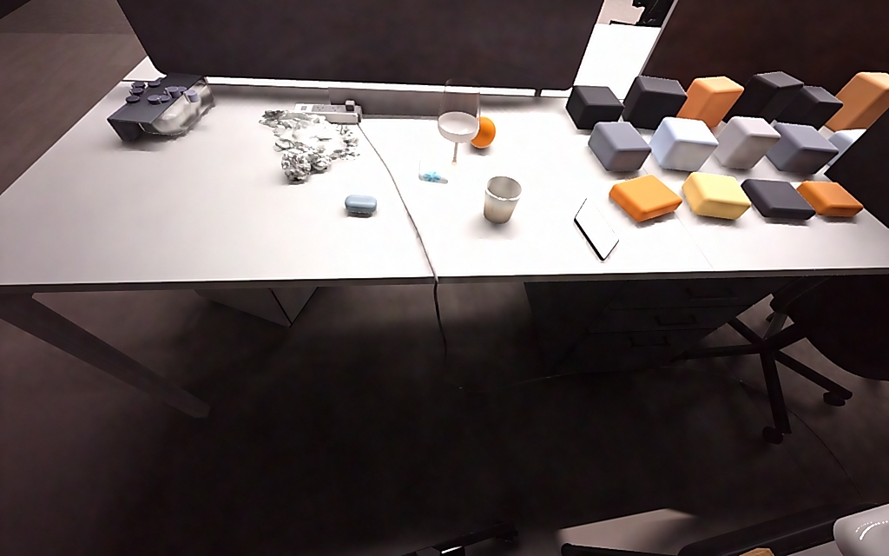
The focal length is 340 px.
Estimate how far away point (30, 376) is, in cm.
117.6
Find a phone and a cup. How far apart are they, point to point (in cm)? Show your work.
Phone: pixel (596, 239), depth: about 69.1 cm
Cup: pixel (510, 193), depth: about 71.3 cm
Difference across the image: about 20.0 cm
Depth difference = 71.3 - 69.1 = 2.2 cm
Distance = sqrt(difference across the image^2 + depth difference^2) = sqrt(20.0^2 + 2.2^2) = 20.1 cm
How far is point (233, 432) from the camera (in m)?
1.12
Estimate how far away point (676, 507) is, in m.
1.08
